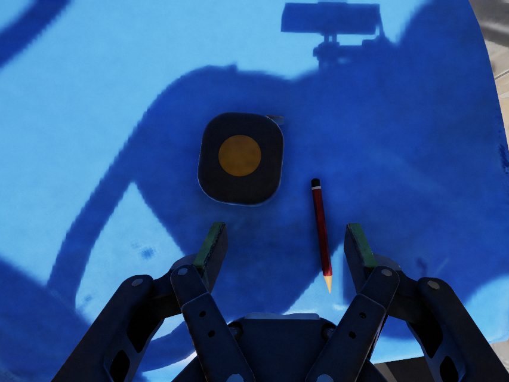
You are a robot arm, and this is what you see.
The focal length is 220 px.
[INFO] approach-axis distance from fingertips to the red pencil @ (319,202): 2 cm
[INFO] point (424,68) gripper-relative location: 11 cm right, then 10 cm up, then 8 cm forward
[INFO] the red pencil horizontal side vs hand: right
[INFO] jaw alignment to point (65,210): 17 cm left, then 0 cm up
